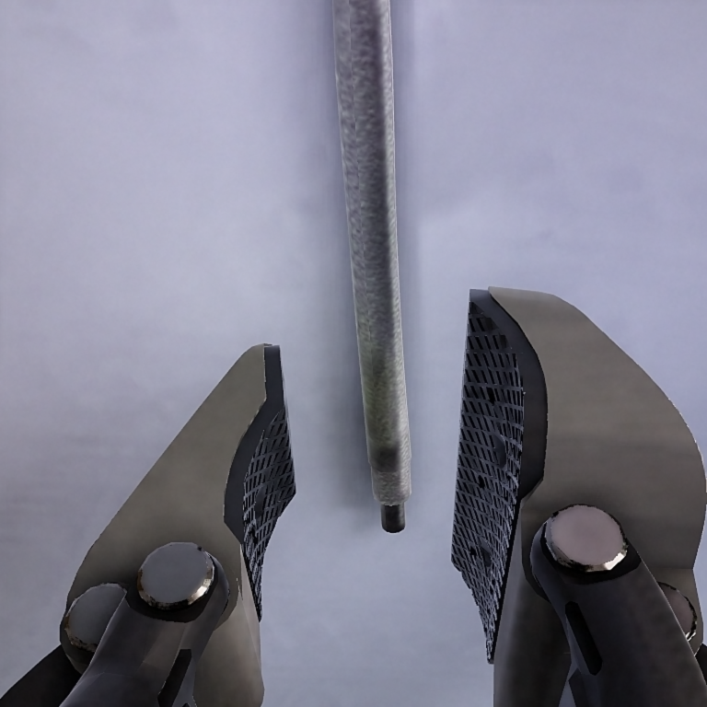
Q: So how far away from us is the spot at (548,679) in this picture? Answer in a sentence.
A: The spot at (548,679) sits 8.9 cm from the camera.
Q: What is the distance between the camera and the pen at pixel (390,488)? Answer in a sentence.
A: The range from the camera to the pen at pixel (390,488) is 18.0 cm.
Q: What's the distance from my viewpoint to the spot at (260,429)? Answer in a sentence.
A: The spot at (260,429) is at a depth of 10.7 cm.
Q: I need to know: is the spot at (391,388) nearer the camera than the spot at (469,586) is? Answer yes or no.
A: no
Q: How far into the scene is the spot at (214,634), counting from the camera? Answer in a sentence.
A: Relative to the camera, the spot at (214,634) sits at a depth of 8.4 cm.
